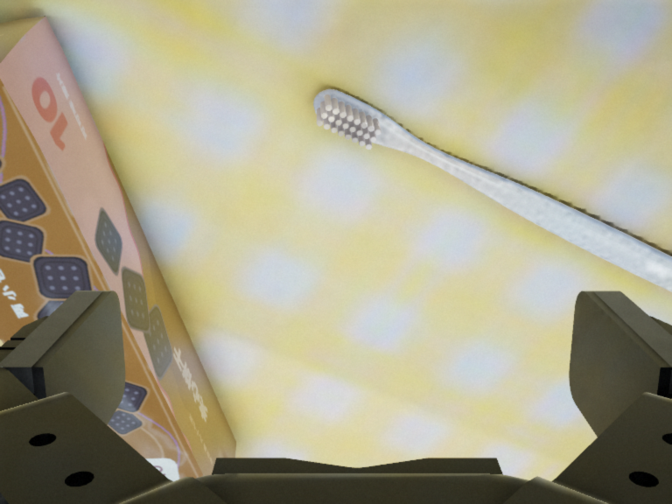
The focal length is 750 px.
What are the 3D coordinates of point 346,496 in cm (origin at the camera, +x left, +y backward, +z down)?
(-0.1, -7.4, 2.4)

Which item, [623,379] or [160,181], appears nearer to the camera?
[623,379]

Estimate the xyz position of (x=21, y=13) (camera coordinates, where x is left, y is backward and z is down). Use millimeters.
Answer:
(111, -266, -84)

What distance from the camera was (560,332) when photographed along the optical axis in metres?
0.36

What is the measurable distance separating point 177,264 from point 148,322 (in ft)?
0.12

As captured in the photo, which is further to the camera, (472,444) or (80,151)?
(472,444)

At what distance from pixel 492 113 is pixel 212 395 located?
0.19 metres

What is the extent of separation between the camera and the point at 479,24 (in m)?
0.28

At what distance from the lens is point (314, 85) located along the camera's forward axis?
0.29 meters

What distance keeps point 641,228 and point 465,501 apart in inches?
11.28

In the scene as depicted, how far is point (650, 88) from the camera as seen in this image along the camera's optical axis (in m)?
0.29

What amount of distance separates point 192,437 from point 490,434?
0.539 ft

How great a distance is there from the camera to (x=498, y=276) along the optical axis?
34.2 centimetres

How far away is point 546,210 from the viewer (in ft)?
1.03

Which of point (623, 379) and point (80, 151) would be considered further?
point (80, 151)

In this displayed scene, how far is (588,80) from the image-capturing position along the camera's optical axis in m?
0.29

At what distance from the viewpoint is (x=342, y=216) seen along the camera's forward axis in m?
0.32
